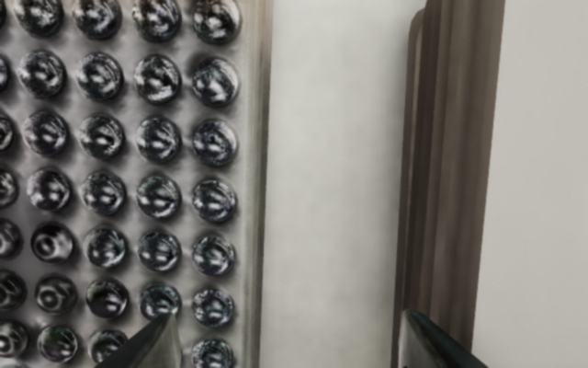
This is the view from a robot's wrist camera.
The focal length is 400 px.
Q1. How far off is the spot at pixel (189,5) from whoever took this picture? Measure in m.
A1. 0.133m

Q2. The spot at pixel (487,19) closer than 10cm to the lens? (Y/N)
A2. Y

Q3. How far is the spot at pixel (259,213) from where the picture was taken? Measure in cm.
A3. 15.0cm

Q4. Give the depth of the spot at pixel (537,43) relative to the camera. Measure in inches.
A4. 3.1in

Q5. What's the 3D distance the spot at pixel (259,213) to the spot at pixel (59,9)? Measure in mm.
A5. 98mm

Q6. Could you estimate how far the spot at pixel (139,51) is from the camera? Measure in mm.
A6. 136mm

